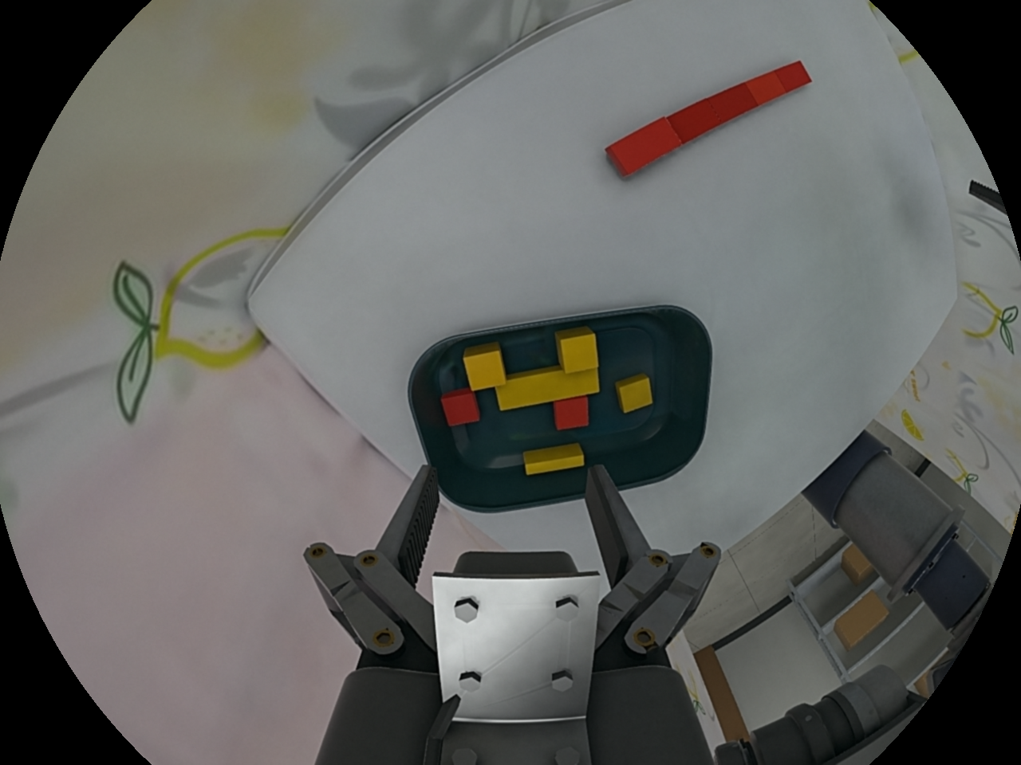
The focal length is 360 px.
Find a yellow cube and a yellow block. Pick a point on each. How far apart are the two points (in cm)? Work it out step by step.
Yellow cube: pixel (478, 358), depth ≈ 28.3 cm
Yellow block: pixel (545, 463), depth ≈ 33.1 cm
Difference in the image plane ≈ 11.1 cm
Depth difference = 33.1 − 28.3 = 4.8 cm
Distance = √(difference in the image plane² + depth difference²) = √(11.1² + 4.8²) = 12.1 cm
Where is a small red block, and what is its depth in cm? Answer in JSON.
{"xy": [456, 402], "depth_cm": 31.1}
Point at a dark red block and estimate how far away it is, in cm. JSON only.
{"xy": [731, 107], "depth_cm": 21.5}
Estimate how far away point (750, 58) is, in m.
0.199
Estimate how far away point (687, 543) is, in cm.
43.7
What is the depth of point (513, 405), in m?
0.316
